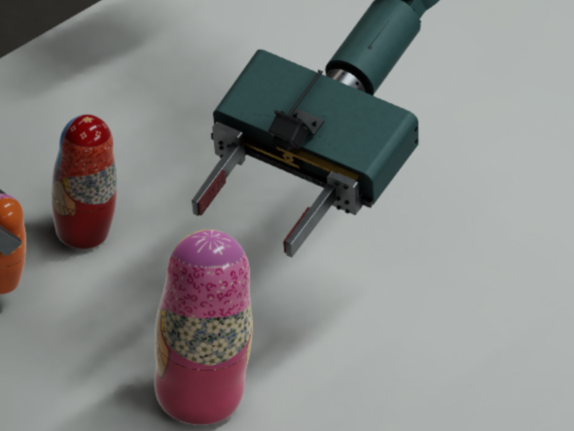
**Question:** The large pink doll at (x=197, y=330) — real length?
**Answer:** Roughly 0.12 metres

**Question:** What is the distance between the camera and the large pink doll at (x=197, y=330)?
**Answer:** Roughly 2.54 metres

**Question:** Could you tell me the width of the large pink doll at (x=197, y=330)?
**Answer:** Roughly 0.07 metres

